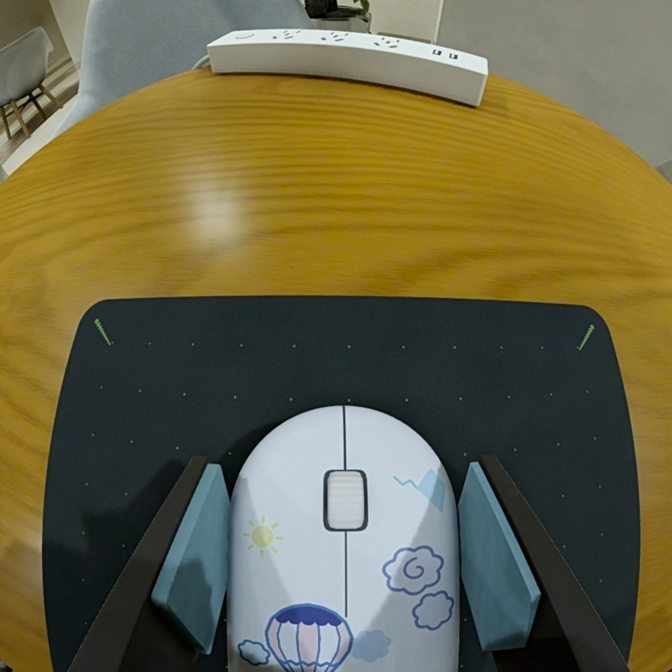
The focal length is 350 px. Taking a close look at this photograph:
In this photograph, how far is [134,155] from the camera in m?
0.189

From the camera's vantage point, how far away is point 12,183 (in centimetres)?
19.7

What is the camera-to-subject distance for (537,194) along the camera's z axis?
169 millimetres

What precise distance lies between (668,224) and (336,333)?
27.6 cm

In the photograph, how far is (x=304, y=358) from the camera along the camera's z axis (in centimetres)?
12.3

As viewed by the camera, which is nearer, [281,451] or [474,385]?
[281,451]

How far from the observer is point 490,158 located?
0.182 m

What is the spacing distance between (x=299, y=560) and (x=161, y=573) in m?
0.033

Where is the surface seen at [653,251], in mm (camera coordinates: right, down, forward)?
(210, -56, 156)

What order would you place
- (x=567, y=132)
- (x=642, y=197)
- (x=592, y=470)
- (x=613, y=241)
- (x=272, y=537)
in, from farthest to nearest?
(x=567, y=132) > (x=642, y=197) > (x=613, y=241) > (x=592, y=470) > (x=272, y=537)

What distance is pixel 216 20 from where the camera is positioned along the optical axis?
0.551 m

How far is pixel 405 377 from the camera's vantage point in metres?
0.120

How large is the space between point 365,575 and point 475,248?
0.140m

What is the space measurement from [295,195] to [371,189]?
0.038m

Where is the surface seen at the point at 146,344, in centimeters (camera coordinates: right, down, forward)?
(-7.7, 0.4, 12.6)

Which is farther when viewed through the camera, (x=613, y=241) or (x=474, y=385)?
(x=613, y=241)

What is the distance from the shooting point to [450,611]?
62mm
